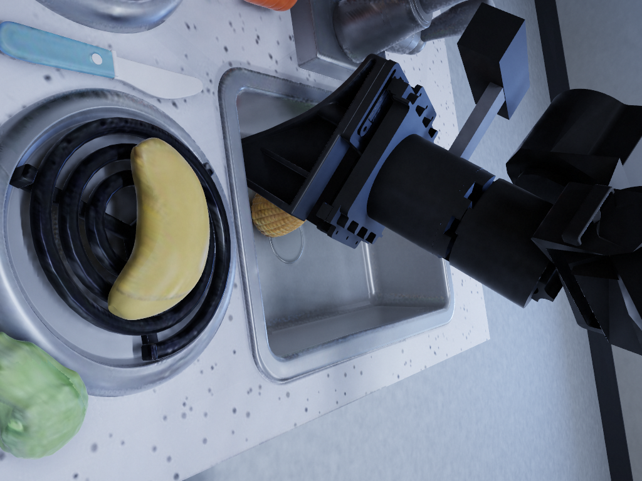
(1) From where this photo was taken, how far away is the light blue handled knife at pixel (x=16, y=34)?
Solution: 24.9 centimetres
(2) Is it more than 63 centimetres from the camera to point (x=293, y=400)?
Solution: No
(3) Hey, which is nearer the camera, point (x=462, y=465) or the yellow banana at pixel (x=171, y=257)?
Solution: The yellow banana at pixel (x=171, y=257)
